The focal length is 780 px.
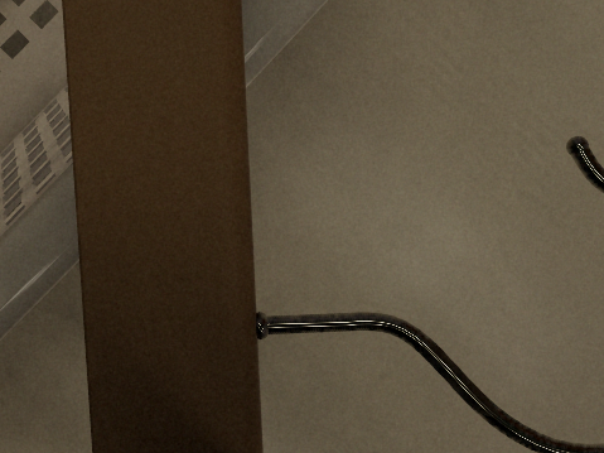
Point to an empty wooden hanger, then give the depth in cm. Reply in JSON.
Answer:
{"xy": [180, 216], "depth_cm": 12.3}

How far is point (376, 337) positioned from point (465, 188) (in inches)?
2.59

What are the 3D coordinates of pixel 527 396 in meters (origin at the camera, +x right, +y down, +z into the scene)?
(0.088, 0.068, 0.317)

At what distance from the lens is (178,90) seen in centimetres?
12.2

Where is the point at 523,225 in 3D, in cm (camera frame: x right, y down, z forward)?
(8.4, 0.0, 30.9)

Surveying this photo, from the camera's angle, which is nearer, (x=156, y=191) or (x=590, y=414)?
(x=156, y=191)

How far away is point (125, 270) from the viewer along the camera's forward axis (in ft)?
0.402

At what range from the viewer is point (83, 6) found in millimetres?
120

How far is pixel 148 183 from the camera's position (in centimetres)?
12.2

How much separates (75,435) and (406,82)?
0.180m

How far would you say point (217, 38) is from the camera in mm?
122

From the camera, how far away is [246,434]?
12.7cm

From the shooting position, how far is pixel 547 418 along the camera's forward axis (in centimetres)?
31.9

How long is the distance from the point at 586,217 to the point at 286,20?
0.600 ft

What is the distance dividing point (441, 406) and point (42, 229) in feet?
0.634

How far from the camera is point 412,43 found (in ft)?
0.963
